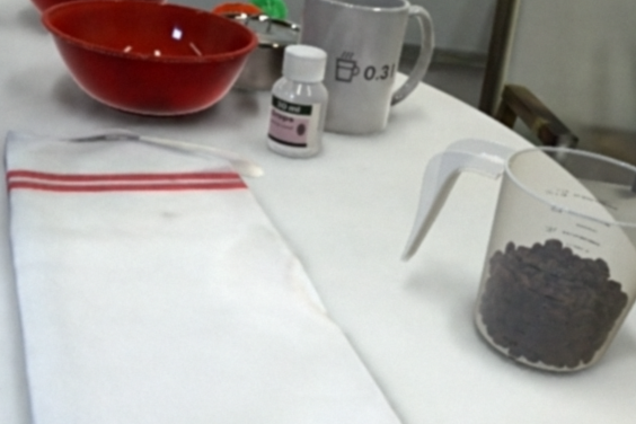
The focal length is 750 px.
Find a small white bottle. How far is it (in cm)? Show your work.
Position in the image: (307, 122)
Edges: (290, 155), (302, 81)
Size in the image = √((302 - 290)² + (155 - 81)²) = 75 px
True size ≈ 5.2 cm
Distance from the camera = focal length · true size / size in the image = 750 · 5.2 / 75 = 52.0 cm
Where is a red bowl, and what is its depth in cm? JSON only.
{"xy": [215, 40], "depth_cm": 62.8}
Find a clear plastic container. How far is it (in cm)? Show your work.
Position in the image: (591, 259)
Edges: (449, 146), (632, 306)
Size in the image = √((632 - 449)² + (306 - 146)²) = 243 px
True size ≈ 11.2 cm
Distance from the camera = focal length · true size / size in the image = 750 · 11.2 / 243 = 34.6 cm
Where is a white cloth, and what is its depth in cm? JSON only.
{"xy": [227, 355], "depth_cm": 33.0}
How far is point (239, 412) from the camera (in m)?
0.301
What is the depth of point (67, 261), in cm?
37.2
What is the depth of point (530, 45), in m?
1.428
